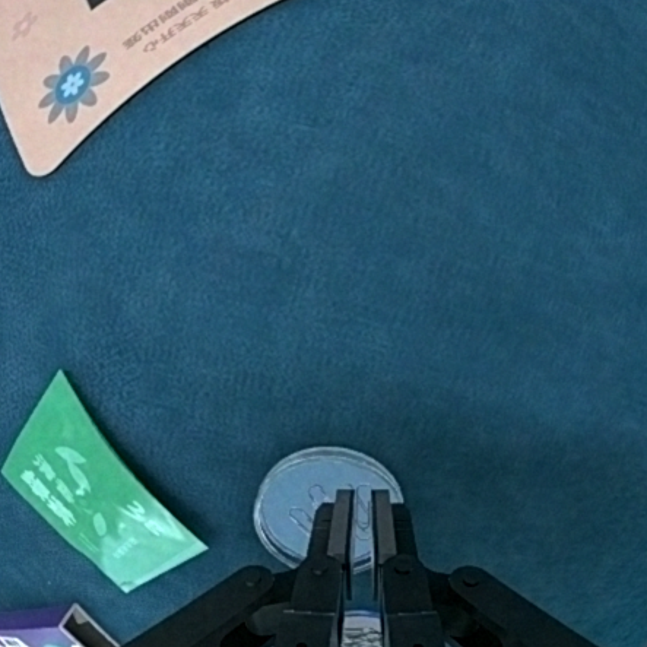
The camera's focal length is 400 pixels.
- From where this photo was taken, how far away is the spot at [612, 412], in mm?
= 133
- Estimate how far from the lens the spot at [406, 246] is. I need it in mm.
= 128
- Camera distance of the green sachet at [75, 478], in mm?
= 145
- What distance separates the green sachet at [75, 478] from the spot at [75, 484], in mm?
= 3
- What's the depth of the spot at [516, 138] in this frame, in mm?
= 119
